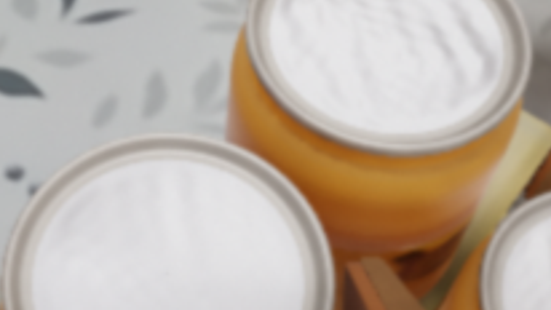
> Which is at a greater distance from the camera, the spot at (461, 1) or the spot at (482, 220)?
The farther one is the spot at (482, 220).
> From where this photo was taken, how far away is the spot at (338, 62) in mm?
Close to 223 millimetres.
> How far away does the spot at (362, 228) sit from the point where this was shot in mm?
Looks like 233 millimetres.
